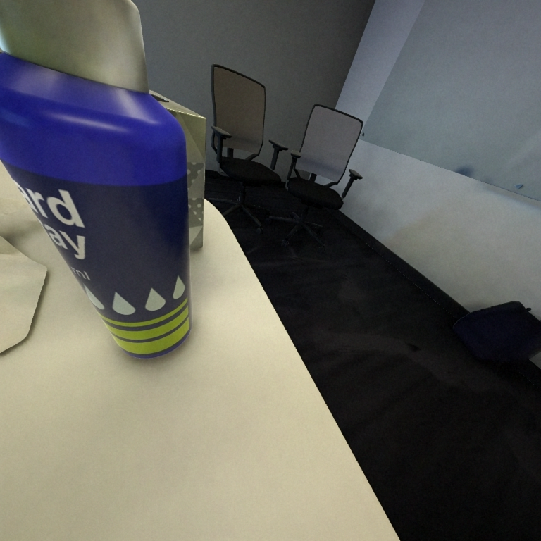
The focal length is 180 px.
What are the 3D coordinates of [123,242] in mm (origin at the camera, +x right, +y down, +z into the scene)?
(-53, -10, 65)

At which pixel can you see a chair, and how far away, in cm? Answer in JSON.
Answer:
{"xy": [239, 169], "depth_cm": 139.7}

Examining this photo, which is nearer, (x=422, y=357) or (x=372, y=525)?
(x=372, y=525)

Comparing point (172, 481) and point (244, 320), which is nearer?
point (172, 481)

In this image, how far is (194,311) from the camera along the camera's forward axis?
0.164m

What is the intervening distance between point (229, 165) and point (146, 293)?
1.579 meters

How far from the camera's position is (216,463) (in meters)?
0.101

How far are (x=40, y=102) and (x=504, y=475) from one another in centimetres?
162.4

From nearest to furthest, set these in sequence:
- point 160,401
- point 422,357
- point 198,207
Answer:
point 160,401, point 198,207, point 422,357

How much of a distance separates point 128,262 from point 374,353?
1.324 metres

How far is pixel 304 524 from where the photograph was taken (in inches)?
3.68

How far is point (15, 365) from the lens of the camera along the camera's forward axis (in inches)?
4.27

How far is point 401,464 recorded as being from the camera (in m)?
0.730

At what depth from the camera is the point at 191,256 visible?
0.214 metres

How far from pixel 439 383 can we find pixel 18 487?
5.147 ft

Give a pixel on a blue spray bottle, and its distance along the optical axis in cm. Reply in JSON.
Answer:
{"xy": [115, 227], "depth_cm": 6.0}

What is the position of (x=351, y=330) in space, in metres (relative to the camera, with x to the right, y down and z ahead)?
(0.529, 0.387, 1.174)

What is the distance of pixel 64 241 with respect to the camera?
0.203 feet

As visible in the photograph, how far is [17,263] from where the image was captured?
147 mm
